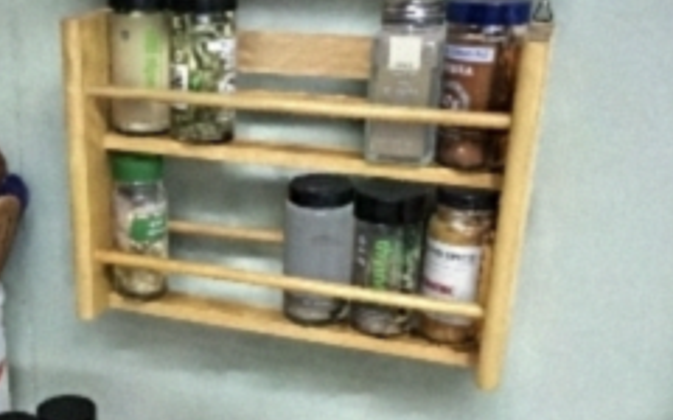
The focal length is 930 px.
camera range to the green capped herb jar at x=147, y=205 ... 27.4 in.
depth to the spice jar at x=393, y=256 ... 26.1 in.
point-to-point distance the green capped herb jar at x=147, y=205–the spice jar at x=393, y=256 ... 7.4 in.
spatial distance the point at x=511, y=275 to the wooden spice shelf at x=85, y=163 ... 12.1 in.
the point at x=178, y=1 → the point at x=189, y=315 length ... 9.3 in.
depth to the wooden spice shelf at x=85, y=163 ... 26.3 in.
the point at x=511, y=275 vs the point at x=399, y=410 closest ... The point at x=511, y=275.
